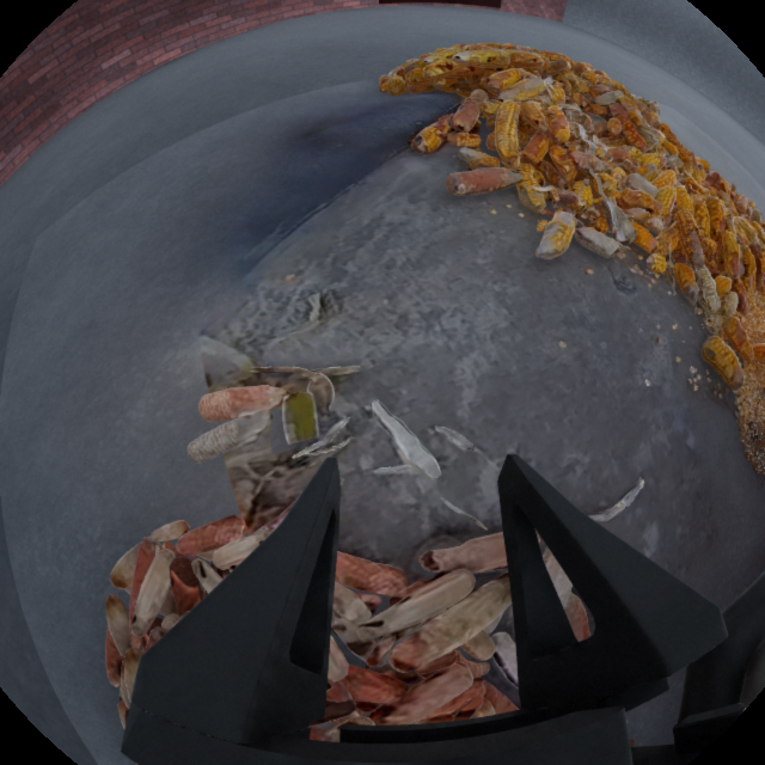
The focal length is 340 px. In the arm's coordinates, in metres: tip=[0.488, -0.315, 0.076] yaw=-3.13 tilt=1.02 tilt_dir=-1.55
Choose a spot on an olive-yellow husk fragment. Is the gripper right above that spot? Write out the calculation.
Olive-yellow husk fragment: at (304, 423)
Spot straight below the gripper: (402, 495)
Error right in the picture ≈ -0.076 m
Error up in the picture ≈ 0.055 m
Picture right, in the arm's axes = (cos(yaw), sin(yaw)) = (cos(-3.13), sin(-3.13)) = (-1.000, -0.012)
Picture up, in the arm's axes = (-sin(yaw), cos(yaw)) = (0.012, -1.000)
Move = error right × picture right + error up × picture up = -0.076 × (-1.000, -0.012) + 0.055 × (0.012, -1.000) = (0.077, -0.054) m
New position = tip + move = (0.488, -0.315) + (0.077, -0.054) = (0.565, -0.369) m
Distance to move = √(0.077² + (-0.054)²) = 0.094 m
Lined up (within 0.02 m)? 0.094 ≥ 0.02, so no
